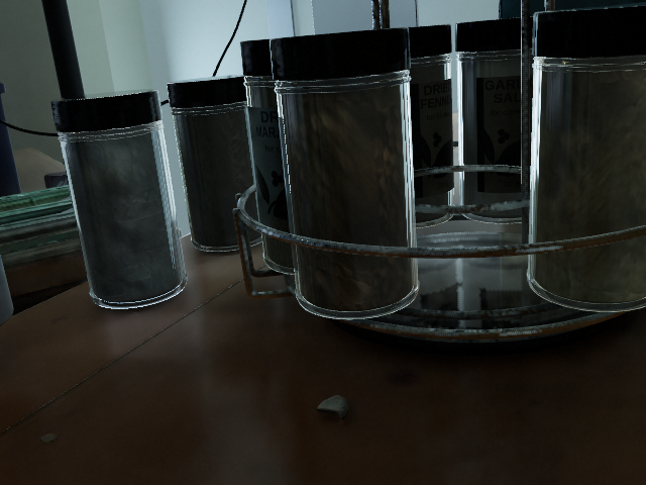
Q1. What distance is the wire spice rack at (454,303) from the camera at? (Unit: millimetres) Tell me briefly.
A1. 246 mm, roughly.

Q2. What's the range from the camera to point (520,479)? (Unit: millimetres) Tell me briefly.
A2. 160 mm from the camera.

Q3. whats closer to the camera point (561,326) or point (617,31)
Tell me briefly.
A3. Going with point (617,31).

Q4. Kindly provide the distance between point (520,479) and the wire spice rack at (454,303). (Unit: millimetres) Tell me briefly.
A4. ~93 mm

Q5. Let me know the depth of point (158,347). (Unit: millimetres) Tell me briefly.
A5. Approximately 251 mm.

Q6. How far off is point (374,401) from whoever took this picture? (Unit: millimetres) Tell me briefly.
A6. The depth is 200 mm.

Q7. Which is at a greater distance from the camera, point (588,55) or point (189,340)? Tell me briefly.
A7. I think point (189,340).

